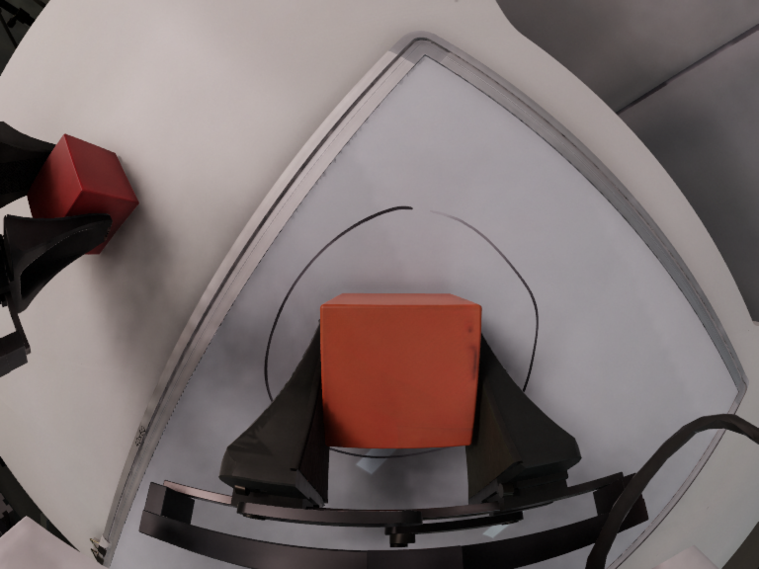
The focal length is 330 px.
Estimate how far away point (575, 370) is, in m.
0.15
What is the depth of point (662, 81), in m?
0.15
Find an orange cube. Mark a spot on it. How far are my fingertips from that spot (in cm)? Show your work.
Where the fingertips would meet: at (396, 332), depth ≈ 13.8 cm
Orange cube: at (380, 348), depth ≈ 9.9 cm
Ahead = object depth - fingertip depth = 9.9 - 13.8 = -3.9 cm
Right of the fingertips ≈ -0.7 cm
Down from the fingertips ≈ -0.1 cm
Distance = sqrt(ahead^2 + right^2 + down^2) = sqrt((-3.9)^2 + (-0.7)^2 + (-0.1)^2) = 4.0 cm
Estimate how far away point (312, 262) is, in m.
0.15
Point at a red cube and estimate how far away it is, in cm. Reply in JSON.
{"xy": [80, 190], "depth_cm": 11.3}
